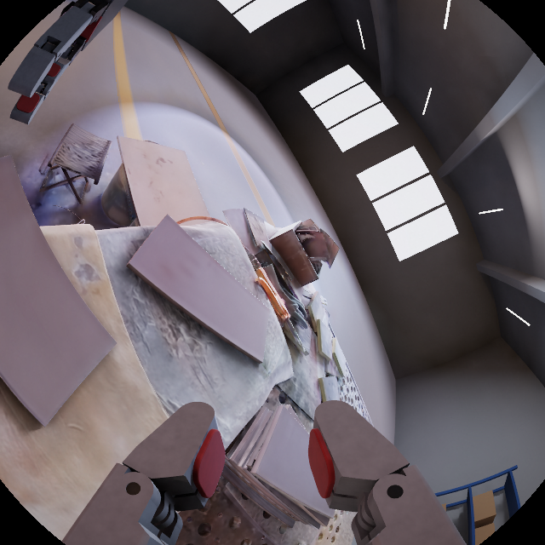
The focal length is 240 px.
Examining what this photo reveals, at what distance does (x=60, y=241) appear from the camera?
188 mm

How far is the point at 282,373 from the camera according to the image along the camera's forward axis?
0.47 metres

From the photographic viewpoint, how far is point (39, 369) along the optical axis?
12.1cm

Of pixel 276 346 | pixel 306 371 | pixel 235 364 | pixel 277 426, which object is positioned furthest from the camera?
pixel 306 371

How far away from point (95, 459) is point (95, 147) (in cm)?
120.4

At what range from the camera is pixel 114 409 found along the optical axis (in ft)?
0.57

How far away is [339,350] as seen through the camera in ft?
2.75

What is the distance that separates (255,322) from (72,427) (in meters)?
0.34

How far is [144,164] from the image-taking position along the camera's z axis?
858 millimetres

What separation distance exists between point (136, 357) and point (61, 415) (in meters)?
0.11

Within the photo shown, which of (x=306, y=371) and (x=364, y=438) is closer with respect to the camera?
(x=364, y=438)

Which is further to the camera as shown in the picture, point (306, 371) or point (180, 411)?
point (306, 371)

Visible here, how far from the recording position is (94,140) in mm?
779

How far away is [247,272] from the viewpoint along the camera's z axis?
0.49 metres

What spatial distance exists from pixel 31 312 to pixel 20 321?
0.64 inches

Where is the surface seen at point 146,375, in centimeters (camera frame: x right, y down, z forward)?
(-14.4, 11.6, 22.4)

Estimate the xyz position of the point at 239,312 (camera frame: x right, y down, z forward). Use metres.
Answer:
(-0.056, 0.070, 0.399)
